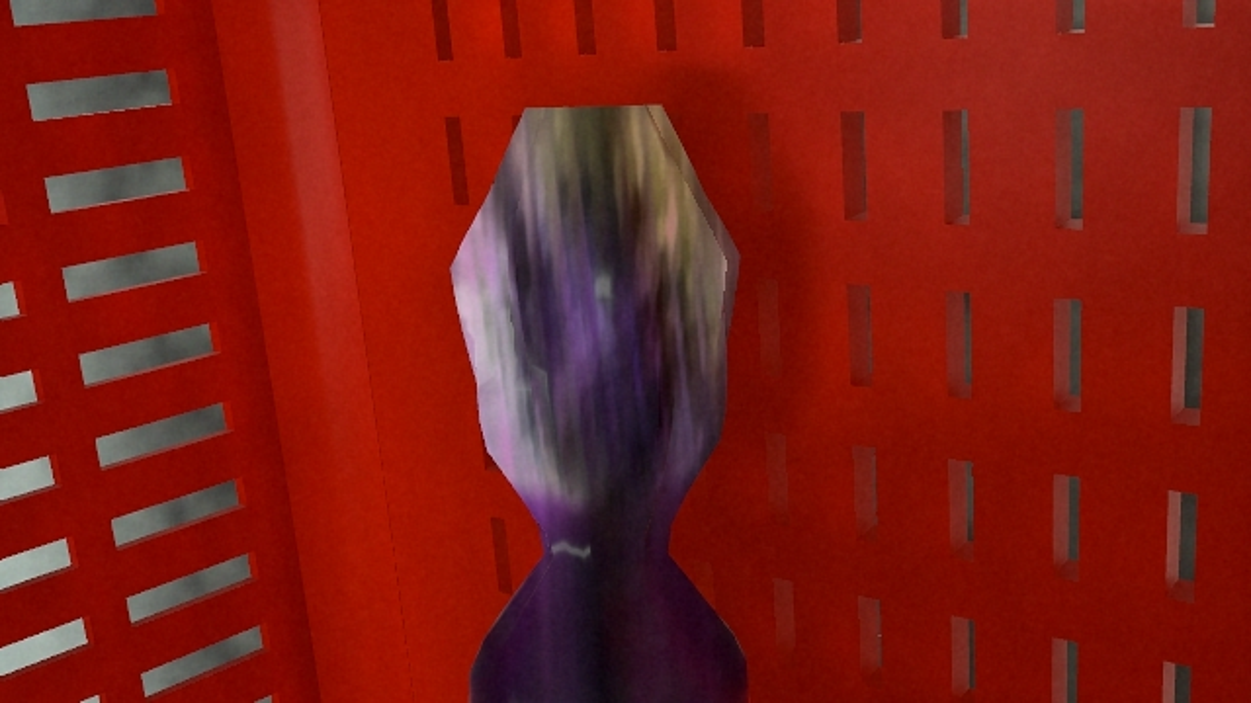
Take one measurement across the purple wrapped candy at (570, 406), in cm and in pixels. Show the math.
Actual size: about 1.6 cm
Edges: (479, 408), (724, 403)
Apparent size = sqrt((724 - 479)^2 + (408 - 403)^2) = 245 px
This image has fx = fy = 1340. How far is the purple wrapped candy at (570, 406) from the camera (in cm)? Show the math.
Depth = focal length * actual size / apparent size = 1340 * 1.6 / 245 = 8.8 cm
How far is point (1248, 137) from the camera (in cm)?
7.6
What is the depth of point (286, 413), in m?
0.126
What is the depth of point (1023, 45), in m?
0.082
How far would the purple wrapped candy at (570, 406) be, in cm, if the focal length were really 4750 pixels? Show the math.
Depth = focal length * actual size / apparent size = 4750 * 1.6 / 245 = 31.0 cm
